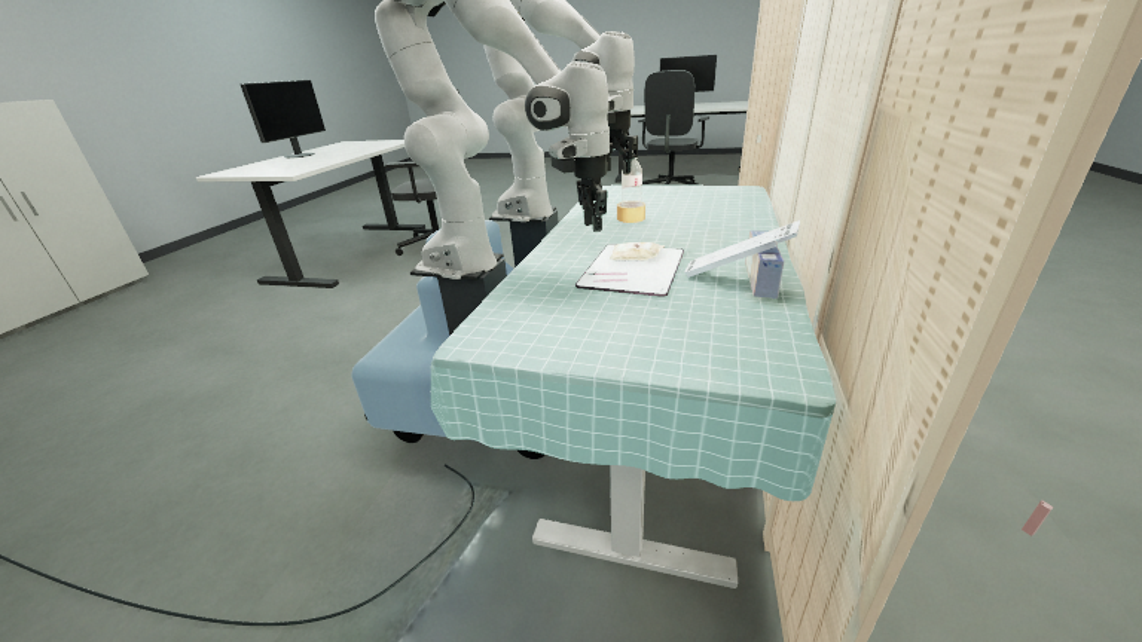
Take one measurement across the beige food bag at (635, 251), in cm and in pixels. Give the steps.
True size: about 12.6 cm
Edges: (612, 251), (659, 251)
Apparent size = 659 - 612 = 47 px
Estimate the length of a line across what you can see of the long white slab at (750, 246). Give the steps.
True size: about 26.3 cm
Edges: (685, 271), (798, 229)
Apparent size = sqrt((798 - 685)^2 + (271 - 229)^2) = 121 px
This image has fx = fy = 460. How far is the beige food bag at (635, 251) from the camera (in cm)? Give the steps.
Depth = focal length * true size / apparent size = 460 * 12.6 / 47 = 123.3 cm
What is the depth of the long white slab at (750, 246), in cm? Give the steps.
Depth = focal length * true size / apparent size = 460 * 26.3 / 121 = 100.0 cm
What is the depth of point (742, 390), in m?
0.74
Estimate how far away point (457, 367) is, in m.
0.87
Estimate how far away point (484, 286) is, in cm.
121.5
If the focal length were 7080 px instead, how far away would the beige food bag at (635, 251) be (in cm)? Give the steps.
Depth = focal length * true size / apparent size = 7080 * 12.6 / 47 = 1898.0 cm
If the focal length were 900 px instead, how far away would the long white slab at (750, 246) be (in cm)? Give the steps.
Depth = focal length * true size / apparent size = 900 * 26.3 / 121 = 195.6 cm
